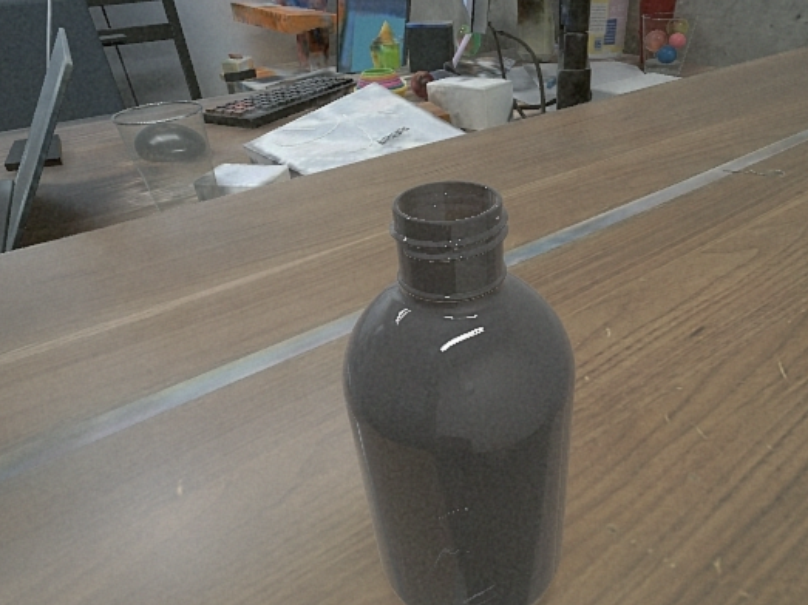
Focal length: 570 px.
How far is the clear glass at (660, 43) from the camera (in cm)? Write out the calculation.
Real size ≈ 8.6 cm
Edges: (642, 43), (688, 43)
Size in the image = 688 - 642 = 46 px
Depth = focal length · real size / size in the image = 570 · 8.6 / 46 = 106.6 cm
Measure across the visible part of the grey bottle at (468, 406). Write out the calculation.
Real size ≈ 5.6 cm
Edges: (346, 406), (573, 406)
Size in the image = 573 - 346 = 227 px
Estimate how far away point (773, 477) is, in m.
0.23
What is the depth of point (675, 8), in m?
1.21
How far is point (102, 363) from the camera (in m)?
0.32
